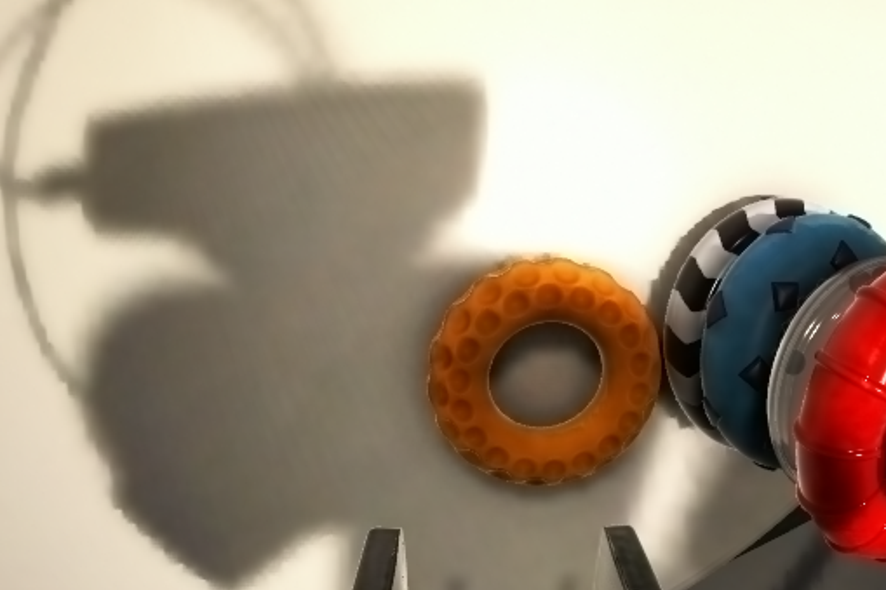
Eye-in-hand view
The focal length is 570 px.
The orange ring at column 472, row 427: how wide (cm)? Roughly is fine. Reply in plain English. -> 8 cm or so.
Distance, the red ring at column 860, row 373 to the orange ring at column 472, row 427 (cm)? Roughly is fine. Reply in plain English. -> Estimated: 13 cm.
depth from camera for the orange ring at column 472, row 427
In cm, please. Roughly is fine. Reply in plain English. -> 20 cm.
